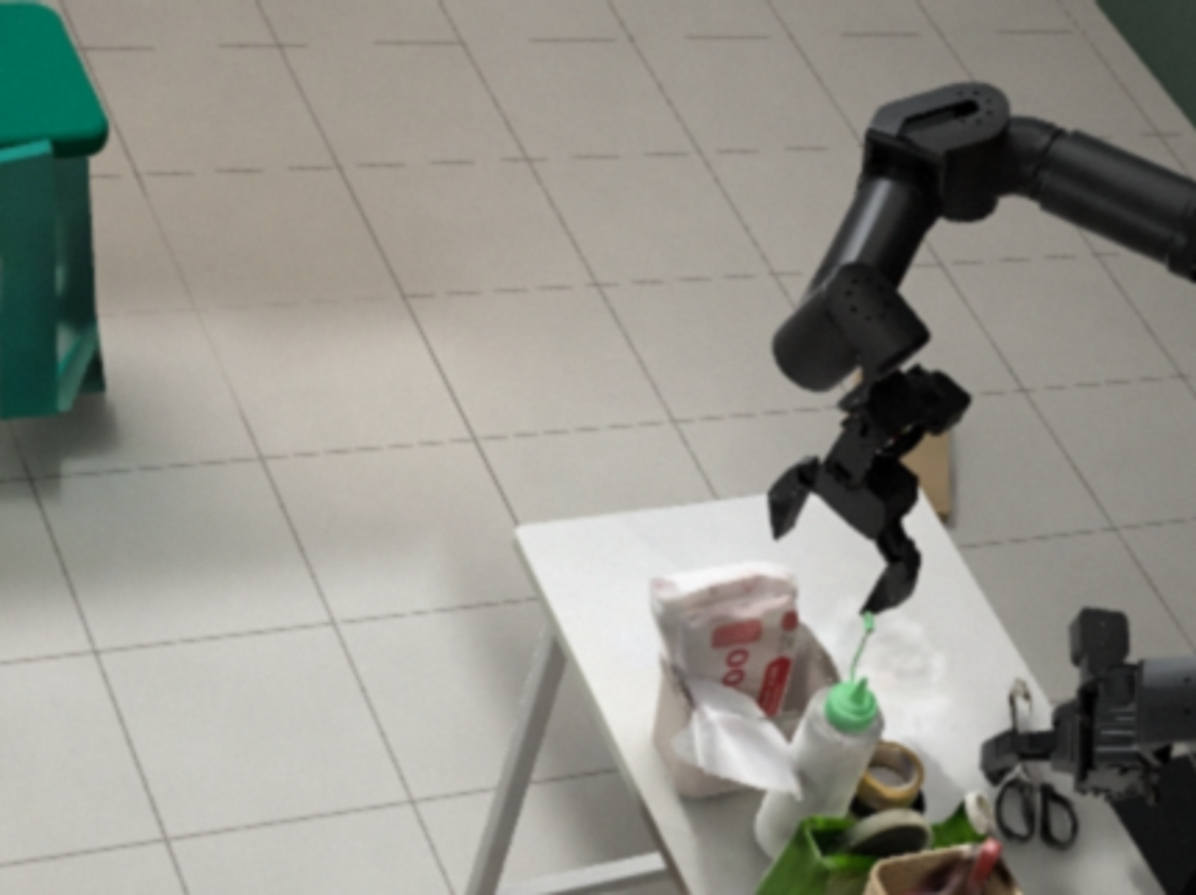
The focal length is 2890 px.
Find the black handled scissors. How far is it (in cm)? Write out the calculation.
Pixel: (1069, 807)
Edges: (1006, 784), (1068, 850)
Apparent size = √((1068 - 1006)² + (850 - 784)²) = 91 px
True size ≈ 9.2 cm
Distance from the camera = focal length × true size / apparent size = 2890 × 9.2 / 91 = 292.2 cm
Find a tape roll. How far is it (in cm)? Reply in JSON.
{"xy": [894, 832], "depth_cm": 257.5}
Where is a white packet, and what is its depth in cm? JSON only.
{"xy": [752, 757], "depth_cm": 254.9}
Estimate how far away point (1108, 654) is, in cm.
261.0
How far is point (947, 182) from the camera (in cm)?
272.4
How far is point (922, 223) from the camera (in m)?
2.684
